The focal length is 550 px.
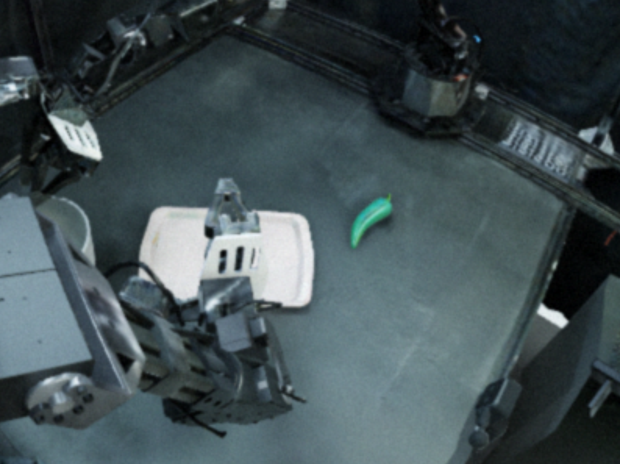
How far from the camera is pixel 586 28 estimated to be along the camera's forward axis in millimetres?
890

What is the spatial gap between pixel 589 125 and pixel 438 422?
70.5 cm

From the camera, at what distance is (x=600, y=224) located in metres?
1.117

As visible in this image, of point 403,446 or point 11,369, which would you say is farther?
point 403,446

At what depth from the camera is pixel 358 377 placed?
63.6cm

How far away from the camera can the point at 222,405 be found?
0.359 m

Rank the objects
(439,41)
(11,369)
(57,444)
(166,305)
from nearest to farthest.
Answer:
(11,369) → (166,305) → (57,444) → (439,41)

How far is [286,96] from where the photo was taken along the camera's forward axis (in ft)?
3.109

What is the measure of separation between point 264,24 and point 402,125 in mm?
393

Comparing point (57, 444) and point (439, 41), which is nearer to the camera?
point (57, 444)

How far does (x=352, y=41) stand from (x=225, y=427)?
0.817m

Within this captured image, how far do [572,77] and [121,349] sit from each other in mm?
1027

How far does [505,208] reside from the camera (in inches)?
33.06

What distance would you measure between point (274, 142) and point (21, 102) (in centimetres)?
40.7

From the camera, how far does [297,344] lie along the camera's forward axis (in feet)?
2.144

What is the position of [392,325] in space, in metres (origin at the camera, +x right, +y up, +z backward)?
(0.105, -0.118, -0.686)

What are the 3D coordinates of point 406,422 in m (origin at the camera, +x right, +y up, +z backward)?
(0.114, -0.219, -0.606)

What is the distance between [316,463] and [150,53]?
2.469ft

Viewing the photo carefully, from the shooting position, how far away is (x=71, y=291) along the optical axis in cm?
22.8

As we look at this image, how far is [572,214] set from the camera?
853mm

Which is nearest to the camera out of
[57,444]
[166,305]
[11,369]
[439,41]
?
[11,369]

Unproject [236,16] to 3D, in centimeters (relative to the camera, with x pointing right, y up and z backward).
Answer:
(-14.7, 44.9, -108.0)

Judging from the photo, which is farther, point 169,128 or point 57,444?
point 169,128
